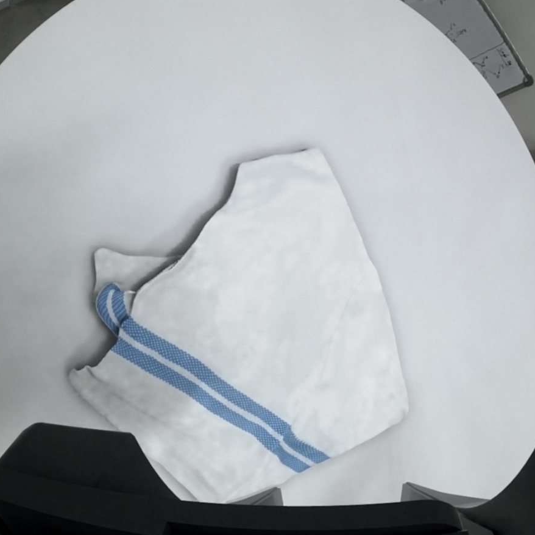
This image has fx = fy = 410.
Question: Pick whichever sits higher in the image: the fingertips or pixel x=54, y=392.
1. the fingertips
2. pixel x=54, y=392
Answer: 2.

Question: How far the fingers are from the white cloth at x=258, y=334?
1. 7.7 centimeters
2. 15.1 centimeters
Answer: 2.

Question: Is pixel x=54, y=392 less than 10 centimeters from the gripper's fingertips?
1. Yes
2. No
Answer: 2.

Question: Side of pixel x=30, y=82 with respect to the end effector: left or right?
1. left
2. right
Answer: 1.

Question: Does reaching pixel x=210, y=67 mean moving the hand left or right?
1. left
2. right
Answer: 1.

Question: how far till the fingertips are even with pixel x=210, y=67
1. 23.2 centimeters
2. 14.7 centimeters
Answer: 1.

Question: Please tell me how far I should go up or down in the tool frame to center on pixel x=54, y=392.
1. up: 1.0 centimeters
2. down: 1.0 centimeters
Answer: 2.

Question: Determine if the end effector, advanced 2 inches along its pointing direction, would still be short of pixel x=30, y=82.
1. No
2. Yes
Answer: 2.

